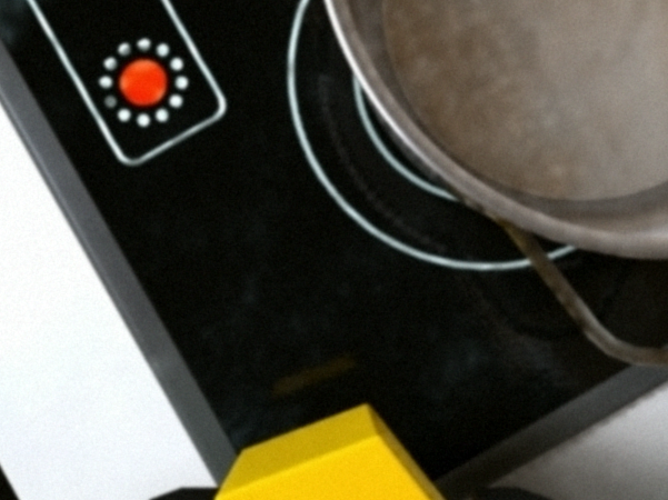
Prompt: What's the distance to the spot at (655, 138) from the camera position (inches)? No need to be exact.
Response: ~8 inches

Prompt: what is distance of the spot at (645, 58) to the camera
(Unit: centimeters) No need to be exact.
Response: ~20 centimeters

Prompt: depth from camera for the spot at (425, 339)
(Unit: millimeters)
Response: ~201 millimeters

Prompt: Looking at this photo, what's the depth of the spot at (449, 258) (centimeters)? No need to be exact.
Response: ~20 centimeters

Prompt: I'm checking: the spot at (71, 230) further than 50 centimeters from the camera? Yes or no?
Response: no

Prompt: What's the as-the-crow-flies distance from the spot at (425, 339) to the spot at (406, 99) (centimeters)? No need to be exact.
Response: ~6 centimeters

